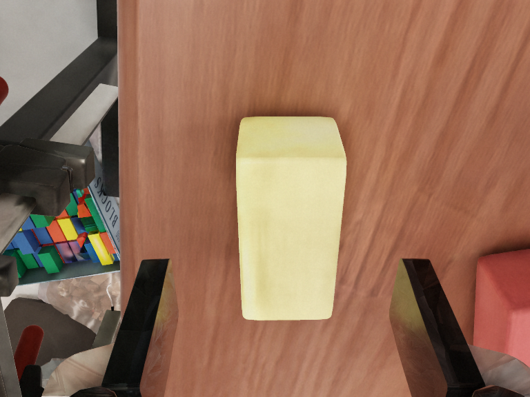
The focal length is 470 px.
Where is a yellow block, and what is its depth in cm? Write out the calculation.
Position in the image: (304, 237)
Endpoints: (291, 116), (291, 319)
Size in pixels = 319 - 116 = 203 px
Physical size ≈ 6.4 cm
Distance from the camera = focal length · physical size / size in pixels = 470 · 6.4 / 203 = 14.8 cm
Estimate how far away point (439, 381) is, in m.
0.09
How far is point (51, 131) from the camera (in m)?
0.52
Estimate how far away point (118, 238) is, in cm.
104.1
